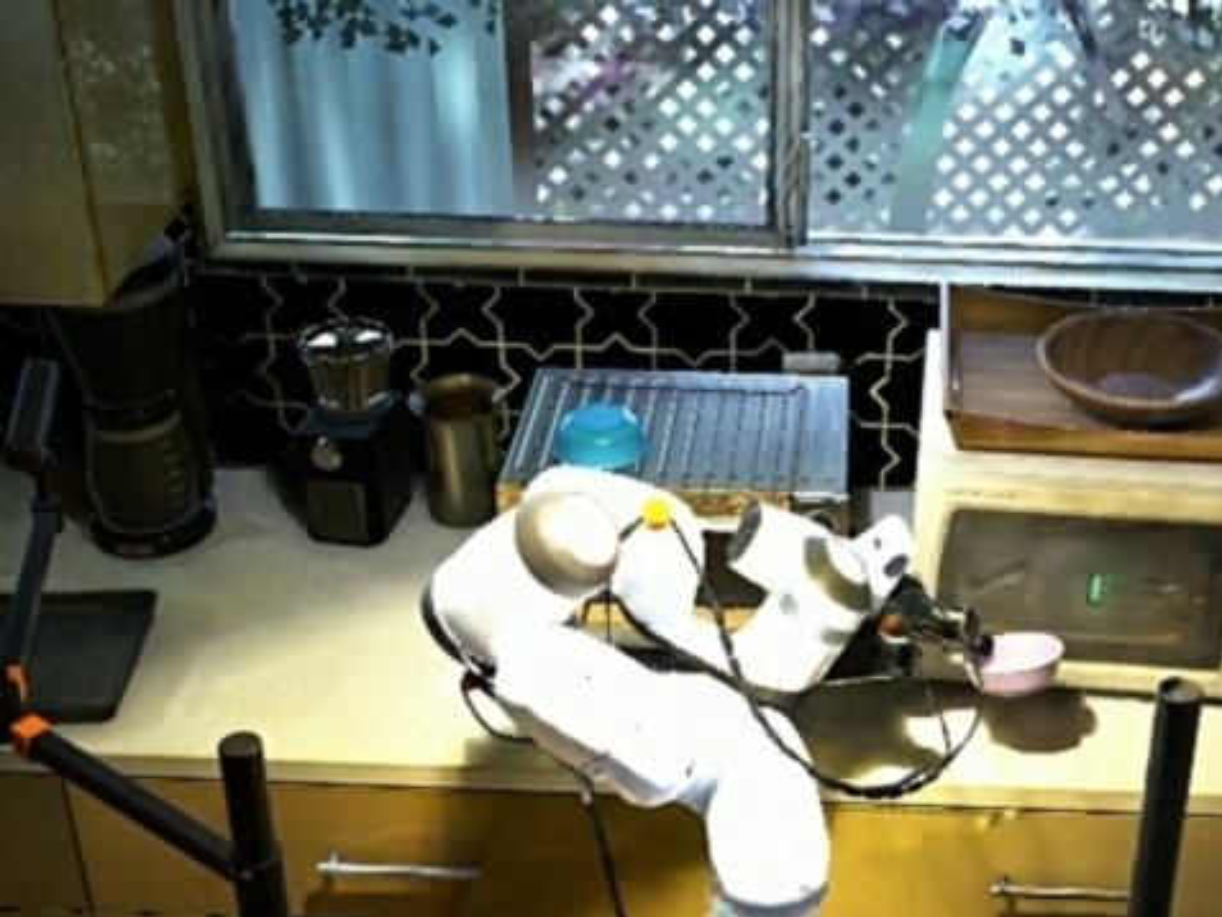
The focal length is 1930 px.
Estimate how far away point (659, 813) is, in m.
2.266
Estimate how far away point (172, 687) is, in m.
2.353
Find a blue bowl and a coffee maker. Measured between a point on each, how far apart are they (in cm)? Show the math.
Blue bowl: pixel (577, 439), depth ≈ 231.2 cm
Coffee maker: pixel (152, 390), depth ≈ 251.1 cm
Offset across the image ≈ 58.1 cm
Depth offset = 251.1 - 231.2 = 19.9 cm
Distance = √(offset across the image² + depth offset²) = √(58.1² + 19.9²) = 61.4 cm
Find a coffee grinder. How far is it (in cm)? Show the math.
Pixel: (352, 467)
Edge pixels: (339, 320), (362, 547)
Size in pixels = √((362 - 339)² + (547 - 320)²) = 228 px
True size ≈ 30.9 cm
Distance = focal length × true size / size in pixels = 1930 × 30.9 / 228 = 261.6 cm
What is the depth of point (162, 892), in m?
2.354
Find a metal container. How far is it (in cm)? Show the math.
Pixel: (464, 470)
Edge pixels: (456, 373), (456, 527)
Size in pixels = 527 - 373 = 154 px
True size ≈ 21.2 cm
Distance = focal length × true size / size in pixels = 1930 × 21.2 / 154 = 265.7 cm
